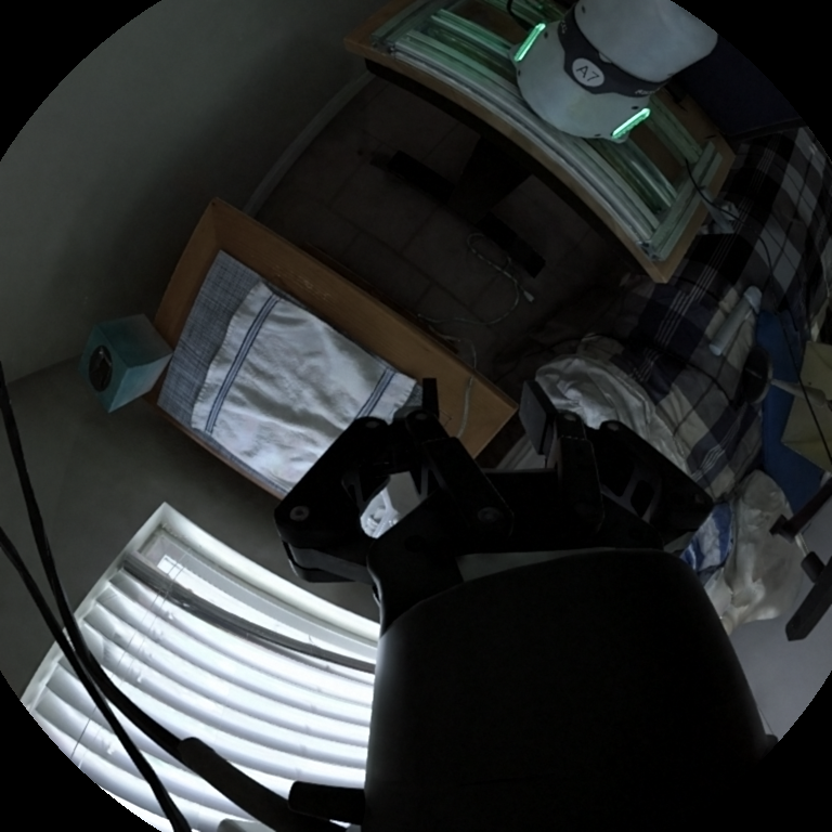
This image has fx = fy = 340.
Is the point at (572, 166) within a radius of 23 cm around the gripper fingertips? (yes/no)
no

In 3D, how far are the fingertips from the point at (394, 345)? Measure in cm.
approximately 36.4 cm

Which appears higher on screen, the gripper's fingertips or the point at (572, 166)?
the point at (572, 166)

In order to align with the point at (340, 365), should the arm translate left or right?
left

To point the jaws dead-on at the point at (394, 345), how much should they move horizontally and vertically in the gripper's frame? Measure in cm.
7.9 cm to the left; 8.1 cm down

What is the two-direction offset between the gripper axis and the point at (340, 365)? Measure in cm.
16.2 cm to the left; 10.6 cm down

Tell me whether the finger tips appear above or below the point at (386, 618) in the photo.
above

